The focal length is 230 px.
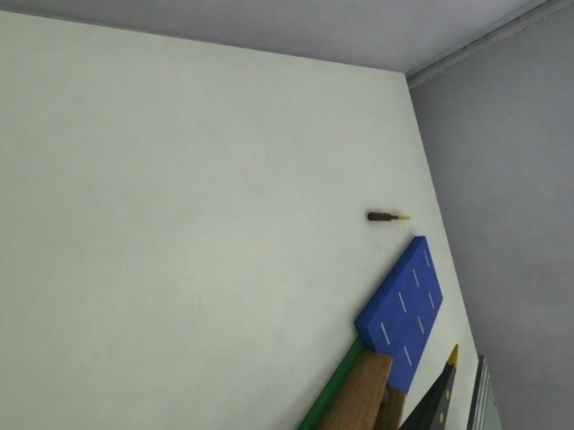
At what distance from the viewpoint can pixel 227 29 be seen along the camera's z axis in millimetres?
192

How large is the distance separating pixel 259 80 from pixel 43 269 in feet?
0.634

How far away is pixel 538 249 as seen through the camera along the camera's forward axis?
421mm

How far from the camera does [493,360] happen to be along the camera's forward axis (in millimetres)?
556

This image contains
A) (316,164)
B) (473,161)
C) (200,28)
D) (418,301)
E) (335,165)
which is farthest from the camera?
(473,161)

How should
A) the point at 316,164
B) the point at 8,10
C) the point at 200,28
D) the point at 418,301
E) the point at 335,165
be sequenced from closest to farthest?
the point at 8,10
the point at 200,28
the point at 316,164
the point at 335,165
the point at 418,301

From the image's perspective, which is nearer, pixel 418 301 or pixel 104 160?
pixel 104 160

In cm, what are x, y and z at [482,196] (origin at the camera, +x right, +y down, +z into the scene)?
(42.8, -3.9, 45.9)

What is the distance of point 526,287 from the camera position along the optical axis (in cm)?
45.6

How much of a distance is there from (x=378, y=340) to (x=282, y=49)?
33.1cm

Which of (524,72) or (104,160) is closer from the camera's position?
(104,160)

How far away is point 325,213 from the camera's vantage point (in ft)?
0.785

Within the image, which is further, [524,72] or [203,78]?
[524,72]

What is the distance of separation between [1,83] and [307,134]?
0.197 meters

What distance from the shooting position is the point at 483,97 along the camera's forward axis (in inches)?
16.11

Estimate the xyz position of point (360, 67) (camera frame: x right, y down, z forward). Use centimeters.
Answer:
(11.2, -21.3, 32.7)

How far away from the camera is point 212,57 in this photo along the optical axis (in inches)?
7.12

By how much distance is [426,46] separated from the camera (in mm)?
368

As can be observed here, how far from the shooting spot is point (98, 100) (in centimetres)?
13.4

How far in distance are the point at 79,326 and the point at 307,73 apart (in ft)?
0.907

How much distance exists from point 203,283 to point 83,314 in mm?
57

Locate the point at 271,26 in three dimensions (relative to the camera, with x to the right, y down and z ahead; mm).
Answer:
(-10, -166, 205)

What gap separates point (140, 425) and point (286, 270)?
0.125 m
